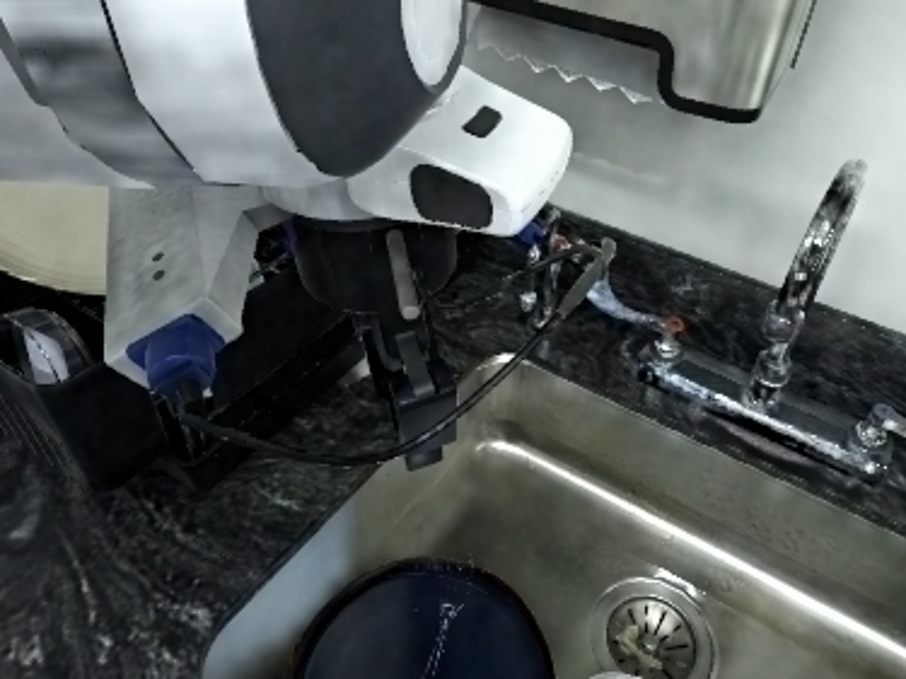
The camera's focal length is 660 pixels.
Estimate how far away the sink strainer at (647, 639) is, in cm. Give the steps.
True span ≈ 8.4 cm
Opposite edges: (608, 624), (693, 657)
Span in pixels = sqrt((693 - 608)^2 + (657 - 624)^2) = 91 px
Distance = focal length * true span / span in pixels = 660 * 8.4 / 91 = 60.9 cm
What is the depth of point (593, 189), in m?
0.708
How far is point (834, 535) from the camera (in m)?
0.612
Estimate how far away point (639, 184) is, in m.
0.678
